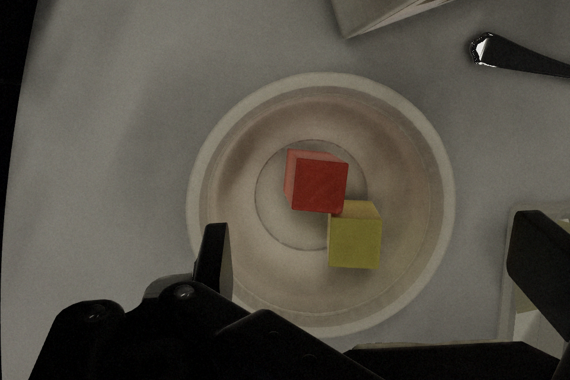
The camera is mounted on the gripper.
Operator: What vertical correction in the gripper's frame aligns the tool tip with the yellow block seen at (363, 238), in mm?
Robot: 55 mm down
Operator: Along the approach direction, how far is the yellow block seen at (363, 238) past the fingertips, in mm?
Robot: 103 mm
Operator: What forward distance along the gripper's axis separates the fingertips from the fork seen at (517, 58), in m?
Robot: 0.192 m
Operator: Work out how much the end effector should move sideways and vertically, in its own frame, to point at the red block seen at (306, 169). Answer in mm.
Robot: 8 mm left / 18 mm down
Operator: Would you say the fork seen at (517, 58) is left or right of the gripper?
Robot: Right
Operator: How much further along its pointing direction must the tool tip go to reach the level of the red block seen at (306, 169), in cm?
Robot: 11.1 cm
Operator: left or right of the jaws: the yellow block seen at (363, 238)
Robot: Right
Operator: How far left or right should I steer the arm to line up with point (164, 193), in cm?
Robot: 9.9 cm left
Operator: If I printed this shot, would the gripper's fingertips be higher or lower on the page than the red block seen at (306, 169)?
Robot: Lower
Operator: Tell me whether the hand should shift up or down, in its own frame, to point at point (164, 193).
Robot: Down
